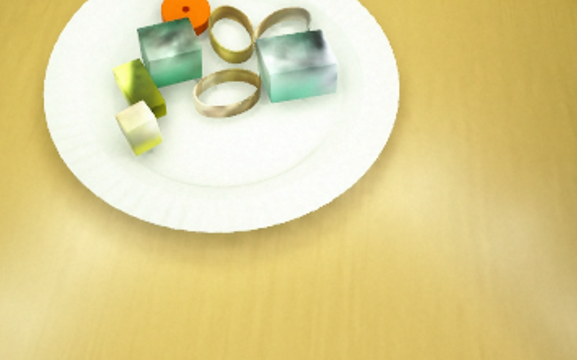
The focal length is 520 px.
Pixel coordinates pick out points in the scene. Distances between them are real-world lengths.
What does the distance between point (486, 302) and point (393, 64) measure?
0.158 meters

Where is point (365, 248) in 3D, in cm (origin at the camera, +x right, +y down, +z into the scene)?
(4.4, 3.9, 30.2)

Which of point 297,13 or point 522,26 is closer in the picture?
point 297,13

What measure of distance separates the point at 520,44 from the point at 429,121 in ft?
0.335

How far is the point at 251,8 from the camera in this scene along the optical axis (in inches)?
14.94

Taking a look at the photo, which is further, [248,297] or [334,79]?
[334,79]

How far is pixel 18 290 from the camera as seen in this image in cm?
27.0

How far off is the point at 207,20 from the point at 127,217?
151mm

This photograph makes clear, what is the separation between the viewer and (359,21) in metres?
0.367

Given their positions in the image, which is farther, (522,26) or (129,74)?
(522,26)

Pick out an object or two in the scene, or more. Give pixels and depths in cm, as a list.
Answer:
- marbled block (315, 61): 32.4 cm
- thin beige ring (209, 80): 33.5 cm
- yellow-green block (136, 72): 32.4 cm
- small green block (173, 46): 31.8 cm

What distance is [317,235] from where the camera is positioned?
303 mm

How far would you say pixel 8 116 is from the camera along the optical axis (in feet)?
1.051

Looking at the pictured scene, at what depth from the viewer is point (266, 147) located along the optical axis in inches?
12.79

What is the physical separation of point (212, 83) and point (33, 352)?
192 mm

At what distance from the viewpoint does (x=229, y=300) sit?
280 mm

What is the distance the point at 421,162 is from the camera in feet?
1.093

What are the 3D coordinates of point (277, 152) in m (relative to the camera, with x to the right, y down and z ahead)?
(-0.007, -0.017, 0.324)
